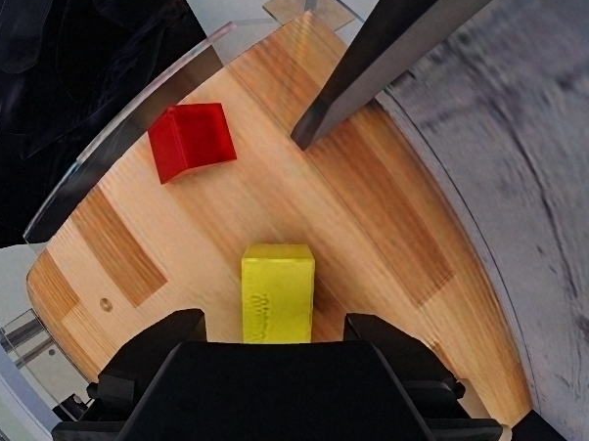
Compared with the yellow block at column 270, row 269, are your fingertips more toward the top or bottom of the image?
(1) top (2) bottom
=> 2
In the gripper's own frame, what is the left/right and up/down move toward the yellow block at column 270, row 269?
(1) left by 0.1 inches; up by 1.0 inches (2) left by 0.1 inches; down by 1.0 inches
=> 1
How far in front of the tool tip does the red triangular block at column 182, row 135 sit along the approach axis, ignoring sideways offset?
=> 0.6 inches
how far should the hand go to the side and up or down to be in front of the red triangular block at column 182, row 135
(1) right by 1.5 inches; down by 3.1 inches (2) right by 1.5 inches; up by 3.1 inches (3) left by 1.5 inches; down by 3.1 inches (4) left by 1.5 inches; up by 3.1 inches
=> 4
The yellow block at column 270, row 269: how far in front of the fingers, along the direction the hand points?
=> 0.3 inches
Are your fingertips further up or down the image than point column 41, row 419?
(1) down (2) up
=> 2
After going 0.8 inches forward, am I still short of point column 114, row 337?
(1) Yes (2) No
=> 1
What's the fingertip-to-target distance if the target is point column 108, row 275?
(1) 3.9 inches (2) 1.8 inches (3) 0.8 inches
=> 1
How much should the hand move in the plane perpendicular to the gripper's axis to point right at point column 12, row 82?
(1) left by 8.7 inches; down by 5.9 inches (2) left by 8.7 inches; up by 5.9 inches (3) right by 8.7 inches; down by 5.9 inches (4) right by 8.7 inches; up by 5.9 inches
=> 2
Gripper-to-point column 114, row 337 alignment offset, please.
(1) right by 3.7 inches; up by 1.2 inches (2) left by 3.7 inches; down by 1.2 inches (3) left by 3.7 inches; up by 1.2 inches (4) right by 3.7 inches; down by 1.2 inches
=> 2
